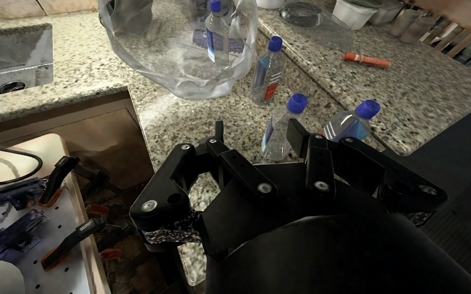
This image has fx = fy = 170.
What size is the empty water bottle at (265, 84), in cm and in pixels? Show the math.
Physical size ≈ 15.2 cm
Edges: (261, 105), (272, 51)
Size in the image = √((272 − 261)² + (105 − 51)²) = 55 px
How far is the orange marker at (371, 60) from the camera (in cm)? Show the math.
Physical size ≈ 8.2 cm
Edges: (360, 59), (390, 64)
Size in the image = √((390 − 360)² + (64 − 59)²) = 30 px
Distance from the camera = focal length × physical size / size in the image = 170 × 8.2 / 30 = 46.5 cm
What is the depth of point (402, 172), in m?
0.09
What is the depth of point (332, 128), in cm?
34.9
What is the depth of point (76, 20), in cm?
68.6
